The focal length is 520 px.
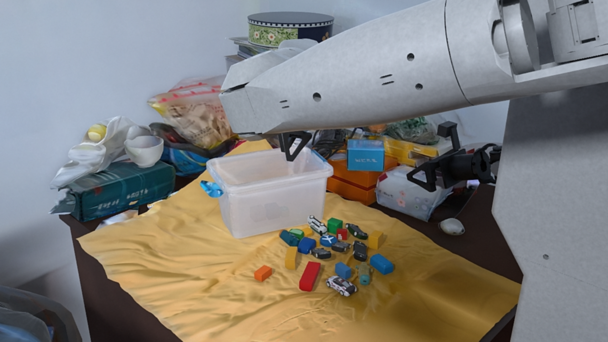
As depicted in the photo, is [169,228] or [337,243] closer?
[337,243]

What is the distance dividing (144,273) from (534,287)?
2.361ft

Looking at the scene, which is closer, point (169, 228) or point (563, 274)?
point (563, 274)

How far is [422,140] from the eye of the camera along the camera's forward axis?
1391 millimetres

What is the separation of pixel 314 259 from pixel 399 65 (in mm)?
685

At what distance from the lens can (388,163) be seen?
1.403 m

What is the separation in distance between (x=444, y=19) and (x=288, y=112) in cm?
20.1

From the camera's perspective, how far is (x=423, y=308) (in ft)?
3.177

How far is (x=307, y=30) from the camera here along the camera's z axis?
144.3cm

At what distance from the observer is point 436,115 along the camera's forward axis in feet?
4.641

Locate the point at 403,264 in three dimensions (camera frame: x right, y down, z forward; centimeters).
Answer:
(21.1, 19.7, 110.3)

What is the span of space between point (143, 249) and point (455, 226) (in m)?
0.708

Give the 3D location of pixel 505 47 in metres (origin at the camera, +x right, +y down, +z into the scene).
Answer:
(0.180, -0.110, 0.466)

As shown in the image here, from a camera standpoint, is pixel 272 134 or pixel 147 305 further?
pixel 147 305

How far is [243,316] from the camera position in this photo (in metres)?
0.940

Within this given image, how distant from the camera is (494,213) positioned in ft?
2.405

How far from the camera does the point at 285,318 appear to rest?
93.7 cm
